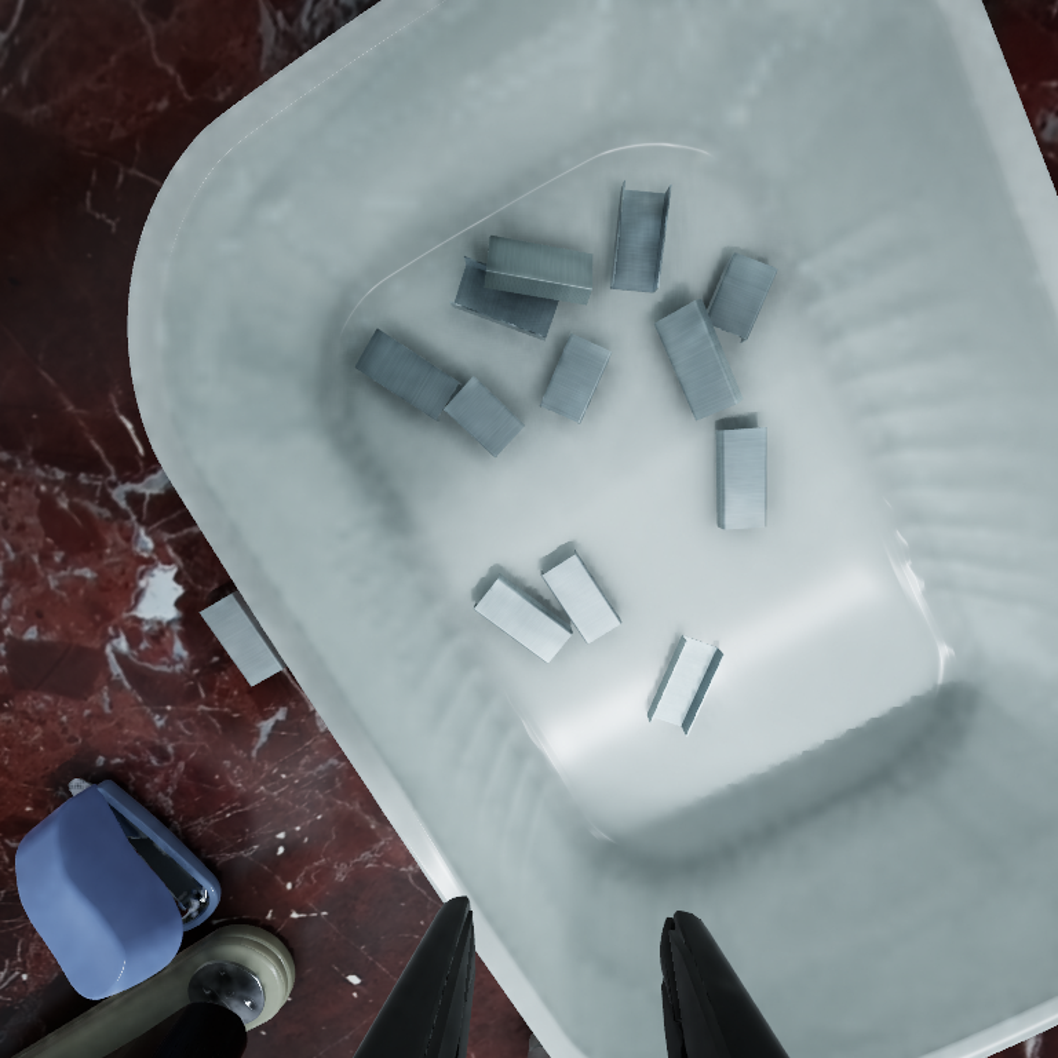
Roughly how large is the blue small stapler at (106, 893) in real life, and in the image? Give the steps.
Actual size ≈ 6.0 cm
Endpoints: (37, 824), (172, 959)
Apparent size = √((172 − 37)² + (959 − 824)²) = 191 px
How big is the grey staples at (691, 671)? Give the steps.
Actual size ≈ 2.9 cm
Endpoints: (669, 721), (704, 643)
Apparent size = √((704 − 669)² + (721 − 643)²) = 85 px
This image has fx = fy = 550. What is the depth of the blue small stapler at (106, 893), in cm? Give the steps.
Depth = focal length × actual size ÷ apparent size = 550 × 6.0 ÷ 191 = 17.3 cm
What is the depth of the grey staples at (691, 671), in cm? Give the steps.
Depth = focal length × actual size ÷ apparent size = 550 × 2.9 ÷ 85 = 18.8 cm
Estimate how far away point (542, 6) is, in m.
0.103
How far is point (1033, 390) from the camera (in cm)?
11.0
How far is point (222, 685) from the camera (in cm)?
18.4
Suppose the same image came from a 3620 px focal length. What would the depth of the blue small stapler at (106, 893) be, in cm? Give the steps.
Depth = focal length × actual size ÷ apparent size = 3620 × 6.0 ÷ 191 = 113.7 cm
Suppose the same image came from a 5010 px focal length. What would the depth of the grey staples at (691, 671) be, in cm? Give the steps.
Depth = focal length × actual size ÷ apparent size = 5010 × 2.9 ÷ 85 = 170.9 cm
